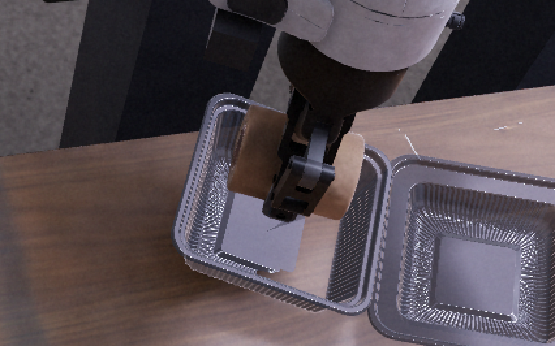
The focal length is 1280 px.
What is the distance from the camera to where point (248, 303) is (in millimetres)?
860

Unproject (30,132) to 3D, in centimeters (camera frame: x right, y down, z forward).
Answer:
(-37.3, -6.2, 193.1)

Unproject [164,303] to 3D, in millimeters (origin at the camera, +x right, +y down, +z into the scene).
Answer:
(-74, 86, 844)

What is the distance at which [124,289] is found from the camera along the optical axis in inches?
33.15

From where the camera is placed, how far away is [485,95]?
1018 millimetres

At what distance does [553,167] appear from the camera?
3.262 ft

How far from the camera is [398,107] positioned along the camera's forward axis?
98.8cm

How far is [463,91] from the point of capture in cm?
164.1

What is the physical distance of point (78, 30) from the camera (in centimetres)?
206.1

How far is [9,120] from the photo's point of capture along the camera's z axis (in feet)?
6.34

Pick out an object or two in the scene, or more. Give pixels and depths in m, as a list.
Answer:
- gray clamshell container (404, 276): 0.899 m
